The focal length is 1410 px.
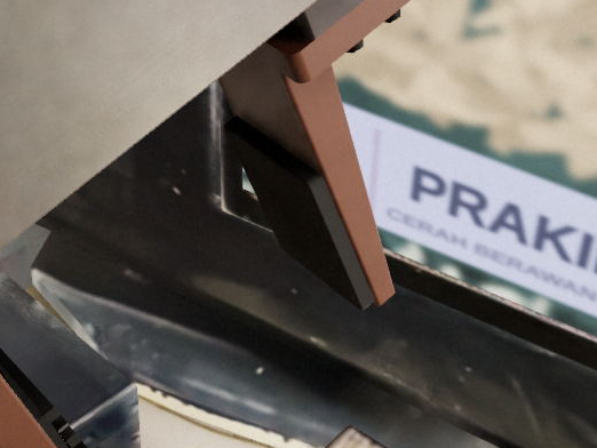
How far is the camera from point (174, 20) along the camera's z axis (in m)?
0.189

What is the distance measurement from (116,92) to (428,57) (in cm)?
29.8

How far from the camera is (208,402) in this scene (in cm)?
63.3

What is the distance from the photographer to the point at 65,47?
18.0cm

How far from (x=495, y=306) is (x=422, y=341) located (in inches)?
2.85

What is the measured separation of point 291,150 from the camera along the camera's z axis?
9.43 inches

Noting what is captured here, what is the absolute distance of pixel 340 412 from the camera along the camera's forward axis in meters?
0.629

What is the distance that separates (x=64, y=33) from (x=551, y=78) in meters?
0.298

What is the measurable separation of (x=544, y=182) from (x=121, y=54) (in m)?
0.316

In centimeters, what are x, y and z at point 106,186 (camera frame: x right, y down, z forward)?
(-8.9, -1.7, 65.3)

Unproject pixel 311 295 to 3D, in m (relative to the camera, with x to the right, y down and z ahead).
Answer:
(0.006, 0.031, 0.621)

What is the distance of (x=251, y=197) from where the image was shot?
568 millimetres

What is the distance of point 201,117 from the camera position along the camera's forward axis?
0.588m

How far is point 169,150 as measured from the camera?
61.2cm

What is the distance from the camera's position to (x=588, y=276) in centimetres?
49.9

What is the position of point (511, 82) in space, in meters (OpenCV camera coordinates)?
(0.070, -0.046, 0.464)
